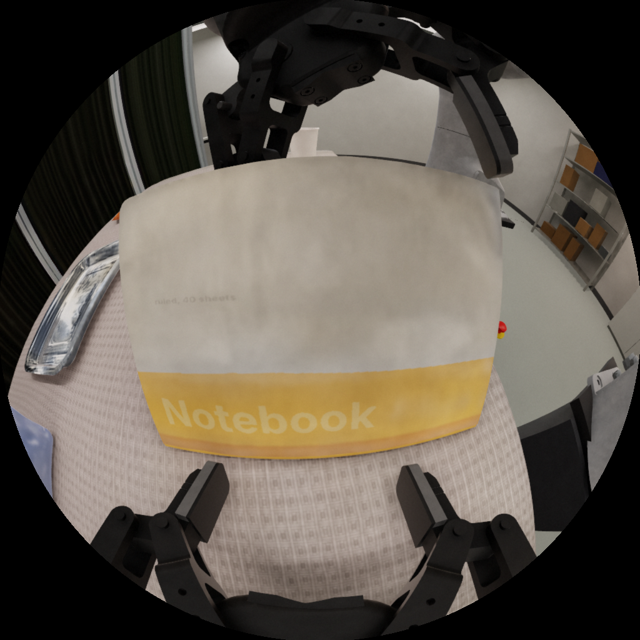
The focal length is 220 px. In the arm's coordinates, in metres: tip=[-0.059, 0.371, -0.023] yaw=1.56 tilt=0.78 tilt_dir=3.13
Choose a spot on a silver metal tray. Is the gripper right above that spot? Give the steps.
Silver metal tray: pixel (88, 287)
Spot straight below the gripper: (313, 473)
Offset right in the image ≈ -0.358 m
Offset up in the image ≈ 0.172 m
Image right, in the arm's axes = (cos(yaw), sin(yaw)) = (cos(1.56), sin(1.56)) = (0.011, 1.000)
Image up, in the arm's axes = (-sin(yaw), cos(yaw)) = (-1.000, 0.011)
Move = offset right × image right + offset up × image up = -0.358 × (0.011, 1.000) + 0.172 × (-1.000, 0.011) = (-0.176, -0.356) m
Goal = tip + move = (-0.059, 0.371) + (-0.176, -0.356) = (-0.235, 0.015) m
Length of the move = √((-0.176)² + (-0.356)²) = 0.397 m
Lined up (within 0.02 m)? 0.397 ≥ 0.02, so no
